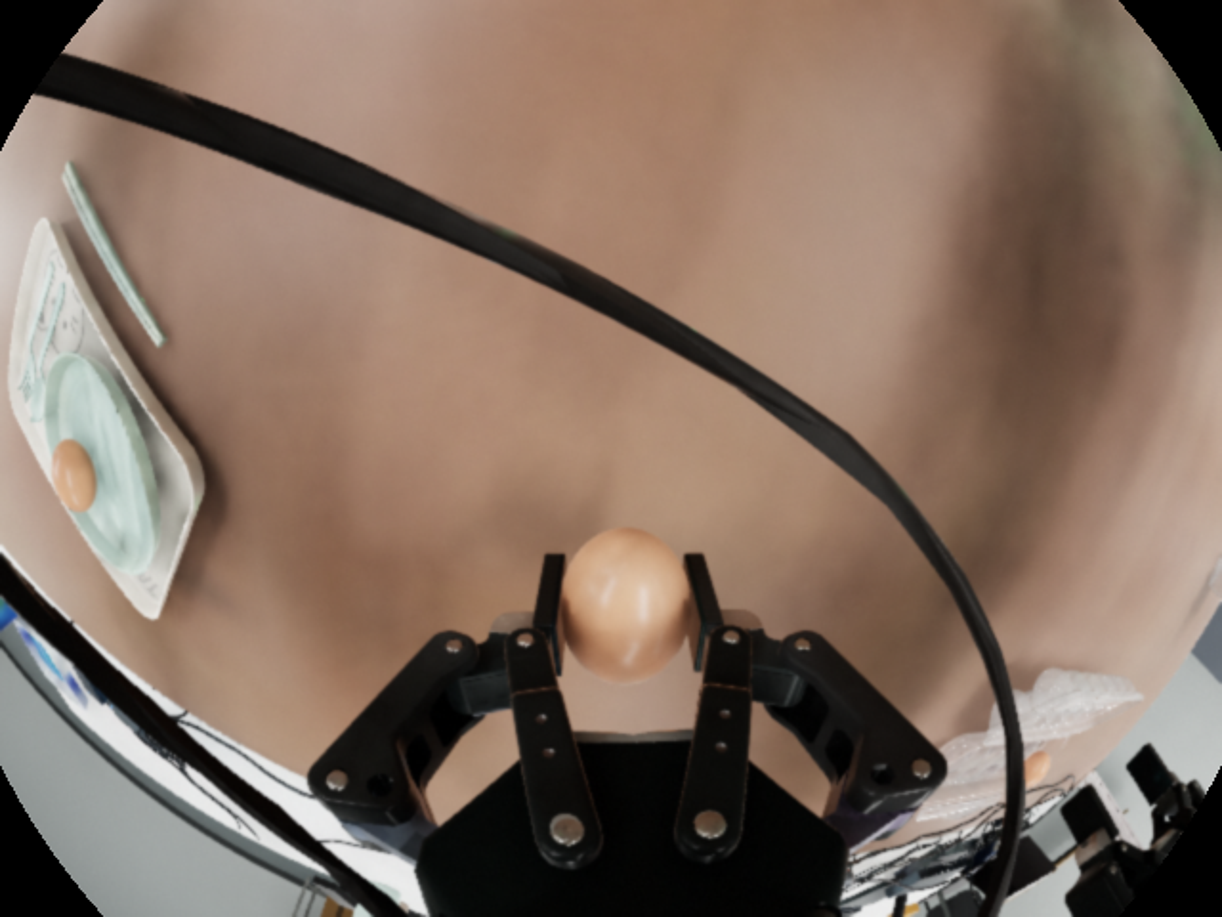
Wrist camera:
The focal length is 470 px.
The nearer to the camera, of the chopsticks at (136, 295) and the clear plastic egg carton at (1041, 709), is the chopsticks.
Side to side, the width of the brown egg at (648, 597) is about 4 cm.
